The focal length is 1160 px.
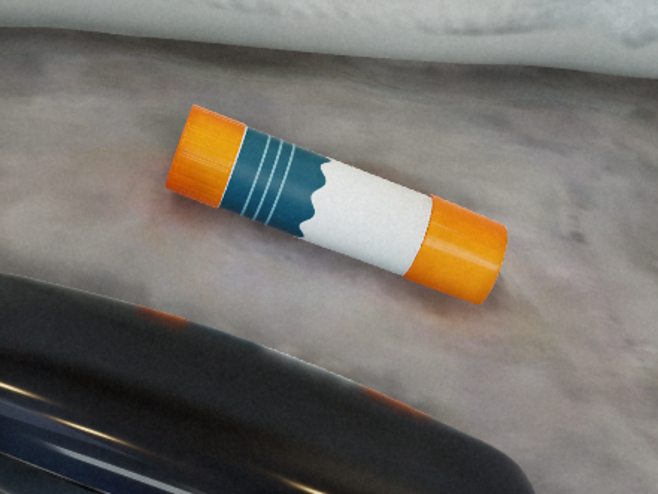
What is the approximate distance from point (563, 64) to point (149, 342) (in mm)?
286

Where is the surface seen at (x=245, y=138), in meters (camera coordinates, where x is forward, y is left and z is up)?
(0.349, 0.025, 0.033)

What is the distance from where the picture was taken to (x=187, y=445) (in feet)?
0.804

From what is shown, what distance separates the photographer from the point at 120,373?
257 millimetres

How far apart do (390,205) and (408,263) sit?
0.019 metres

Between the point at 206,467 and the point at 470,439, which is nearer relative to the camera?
the point at 206,467

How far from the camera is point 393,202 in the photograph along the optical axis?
0.352 metres

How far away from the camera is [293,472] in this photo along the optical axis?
248 mm

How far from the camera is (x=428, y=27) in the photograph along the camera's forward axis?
1.505ft

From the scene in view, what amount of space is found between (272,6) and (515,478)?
0.727 feet

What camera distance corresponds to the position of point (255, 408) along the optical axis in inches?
10.31

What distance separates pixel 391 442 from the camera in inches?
10.58

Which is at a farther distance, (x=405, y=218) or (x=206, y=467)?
(x=405, y=218)

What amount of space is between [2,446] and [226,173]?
0.126 m

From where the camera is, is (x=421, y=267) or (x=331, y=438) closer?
(x=331, y=438)

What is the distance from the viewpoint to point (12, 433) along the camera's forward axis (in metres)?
0.243

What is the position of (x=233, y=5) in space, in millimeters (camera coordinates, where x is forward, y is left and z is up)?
(431, 36, 90)
